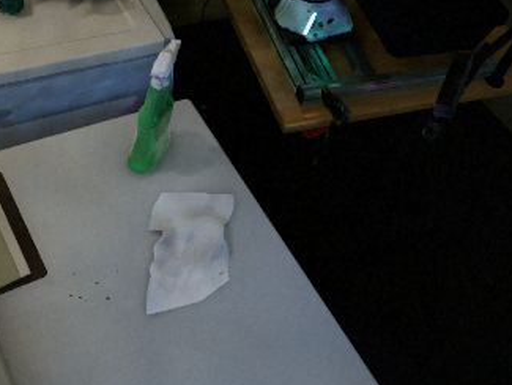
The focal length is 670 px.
object width the white cloth: 0.13 meters
